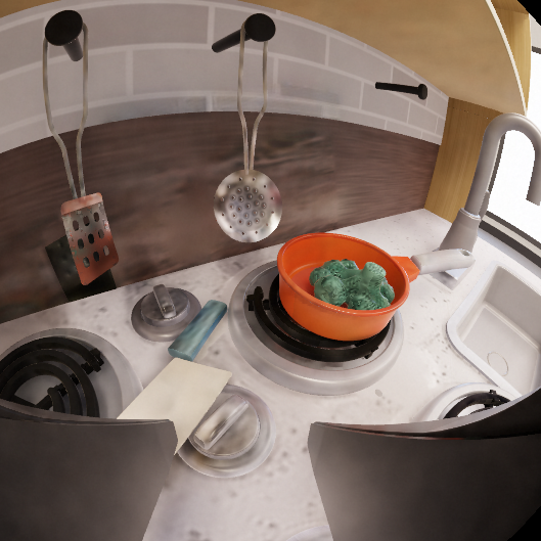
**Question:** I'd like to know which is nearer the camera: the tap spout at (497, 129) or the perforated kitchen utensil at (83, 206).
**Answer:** The perforated kitchen utensil is in front.

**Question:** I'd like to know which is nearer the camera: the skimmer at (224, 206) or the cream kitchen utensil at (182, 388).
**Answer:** The cream kitchen utensil is in front.

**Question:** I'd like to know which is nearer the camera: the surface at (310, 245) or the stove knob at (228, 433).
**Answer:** The stove knob at (228, 433) is in front.

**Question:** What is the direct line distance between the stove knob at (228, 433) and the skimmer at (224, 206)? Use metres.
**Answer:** Around 0.125 metres.

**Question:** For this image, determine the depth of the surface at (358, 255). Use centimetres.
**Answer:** The depth is 20.0 centimetres.

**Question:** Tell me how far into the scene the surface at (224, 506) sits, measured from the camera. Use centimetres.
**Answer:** Depth: 8.1 centimetres.

